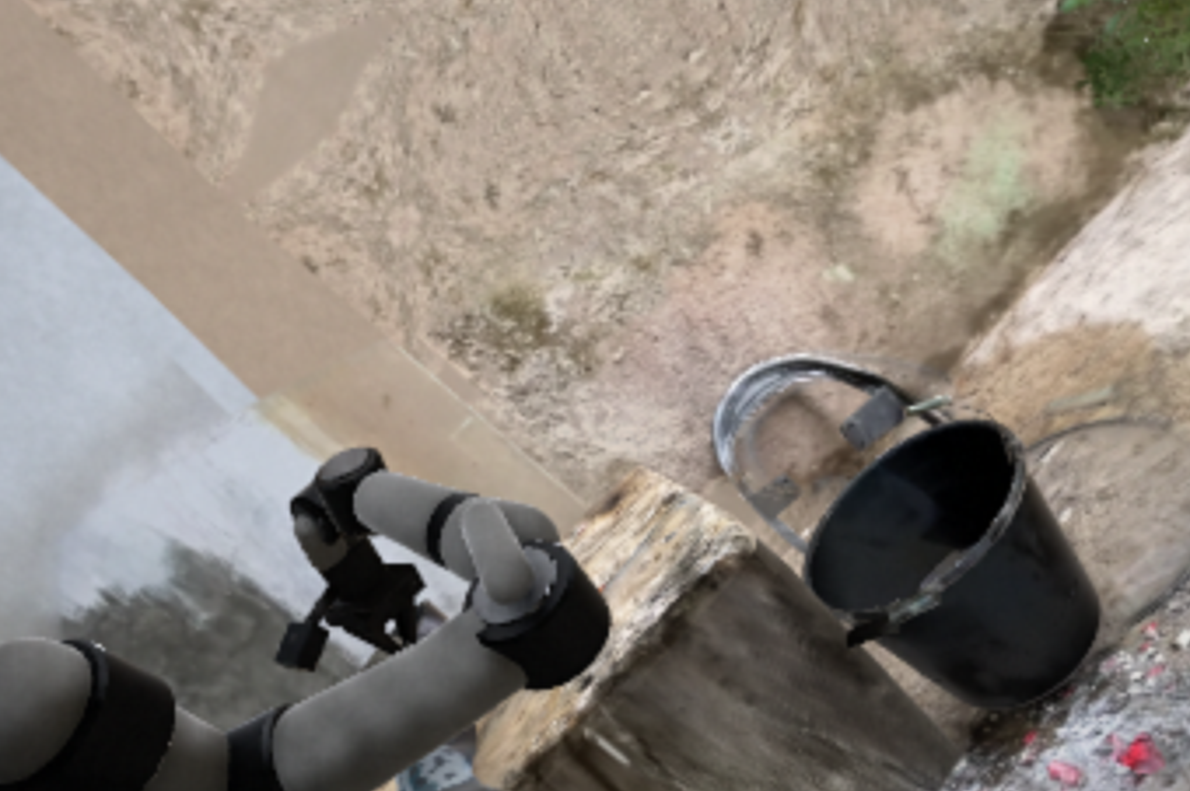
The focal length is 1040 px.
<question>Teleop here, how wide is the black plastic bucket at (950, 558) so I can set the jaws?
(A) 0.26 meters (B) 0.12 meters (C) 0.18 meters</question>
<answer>A</answer>
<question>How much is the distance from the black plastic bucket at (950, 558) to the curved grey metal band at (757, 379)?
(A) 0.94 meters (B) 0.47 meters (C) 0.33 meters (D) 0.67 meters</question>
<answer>B</answer>
